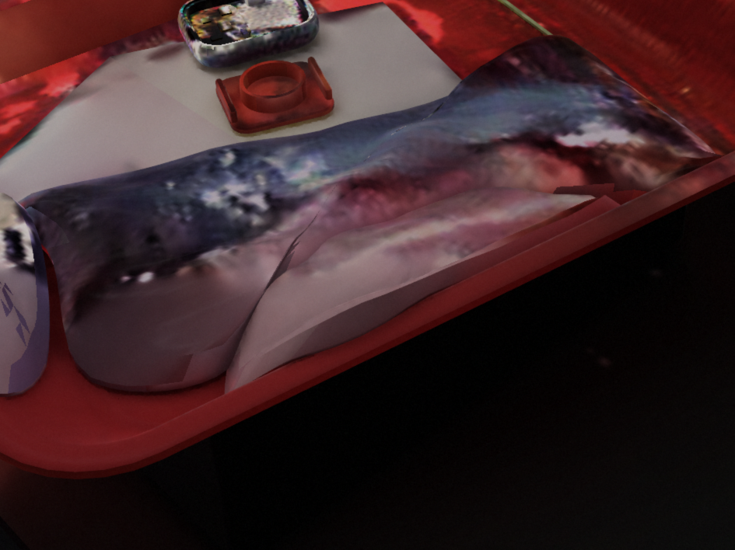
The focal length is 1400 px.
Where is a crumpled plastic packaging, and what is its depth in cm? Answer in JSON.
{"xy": [176, 242], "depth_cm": 40.0}
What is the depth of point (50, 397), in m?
0.359
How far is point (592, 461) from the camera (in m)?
0.421
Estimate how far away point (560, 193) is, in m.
0.403
